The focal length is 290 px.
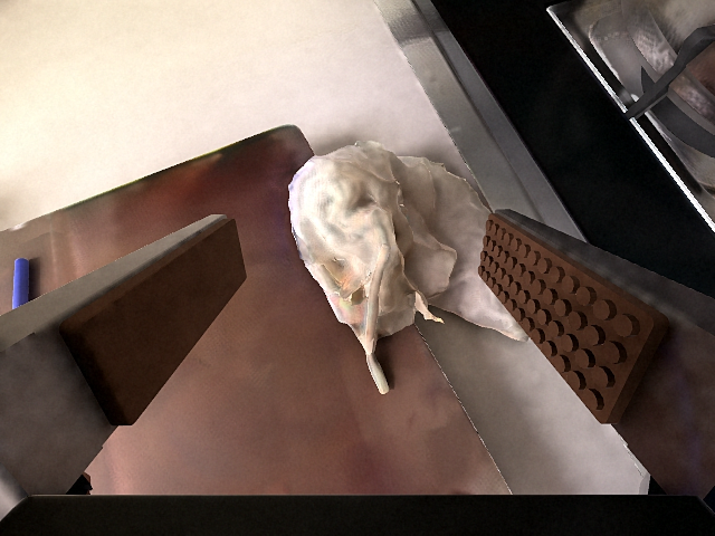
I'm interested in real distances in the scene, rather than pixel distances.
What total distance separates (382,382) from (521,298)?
8.0cm

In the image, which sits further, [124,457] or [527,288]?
[124,457]

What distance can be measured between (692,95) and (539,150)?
0.079 metres

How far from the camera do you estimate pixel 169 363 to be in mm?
56

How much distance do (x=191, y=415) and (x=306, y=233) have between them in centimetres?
9.7

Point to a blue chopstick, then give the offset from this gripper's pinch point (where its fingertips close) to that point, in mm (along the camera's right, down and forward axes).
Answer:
[19, 283], offset (-167, 19, 43)

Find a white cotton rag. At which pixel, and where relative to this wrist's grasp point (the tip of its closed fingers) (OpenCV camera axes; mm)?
(413, 258), offset (29, 6, 54)

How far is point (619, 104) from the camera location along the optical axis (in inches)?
8.35

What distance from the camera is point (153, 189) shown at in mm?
161

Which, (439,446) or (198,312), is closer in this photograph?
(198,312)

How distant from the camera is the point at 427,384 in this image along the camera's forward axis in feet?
0.435

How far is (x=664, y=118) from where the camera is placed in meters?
0.229

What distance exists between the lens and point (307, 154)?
0.538 feet

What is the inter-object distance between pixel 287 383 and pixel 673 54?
0.282 m

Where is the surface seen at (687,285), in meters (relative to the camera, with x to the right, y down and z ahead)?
(0.201, 0.011, 0.179)

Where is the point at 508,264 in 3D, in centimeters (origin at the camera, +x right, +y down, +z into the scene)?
(3.7, -0.1, 7.2)

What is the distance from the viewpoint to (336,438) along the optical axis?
128 millimetres

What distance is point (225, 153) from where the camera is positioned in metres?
0.165

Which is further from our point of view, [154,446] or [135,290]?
[154,446]
